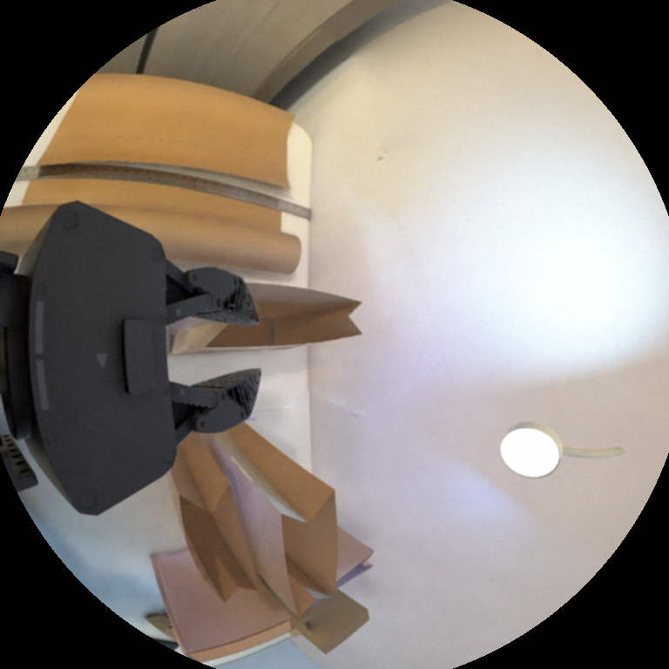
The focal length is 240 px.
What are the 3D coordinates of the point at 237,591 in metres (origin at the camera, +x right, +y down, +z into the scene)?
(-0.189, 0.501, 0.256)

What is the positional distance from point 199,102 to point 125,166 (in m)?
0.254

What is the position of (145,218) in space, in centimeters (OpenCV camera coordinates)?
(-28.9, -17.8, 26.6)

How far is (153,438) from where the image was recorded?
56 mm

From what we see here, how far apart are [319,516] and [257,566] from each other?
0.152m

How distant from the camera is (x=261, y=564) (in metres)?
0.203

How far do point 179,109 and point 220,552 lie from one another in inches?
34.72

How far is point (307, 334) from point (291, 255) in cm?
17.0

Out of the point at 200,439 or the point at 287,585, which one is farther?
the point at 200,439

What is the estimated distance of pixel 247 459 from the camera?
10.59 inches

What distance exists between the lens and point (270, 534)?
17.4cm

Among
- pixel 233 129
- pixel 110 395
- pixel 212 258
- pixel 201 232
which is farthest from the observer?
pixel 233 129

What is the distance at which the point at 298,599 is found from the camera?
17.6 centimetres

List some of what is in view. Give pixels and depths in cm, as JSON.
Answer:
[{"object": "long steel ruler", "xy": [232, 189], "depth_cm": 43.7}, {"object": "standing brown paper bag", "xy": [205, 489], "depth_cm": 20.1}, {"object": "brown kraft paper sheet", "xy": [230, 140], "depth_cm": 41.5}]

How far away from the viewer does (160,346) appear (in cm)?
6.5

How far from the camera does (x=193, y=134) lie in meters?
0.351

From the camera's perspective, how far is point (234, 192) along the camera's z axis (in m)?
0.442

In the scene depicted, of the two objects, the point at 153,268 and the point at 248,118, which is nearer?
the point at 153,268
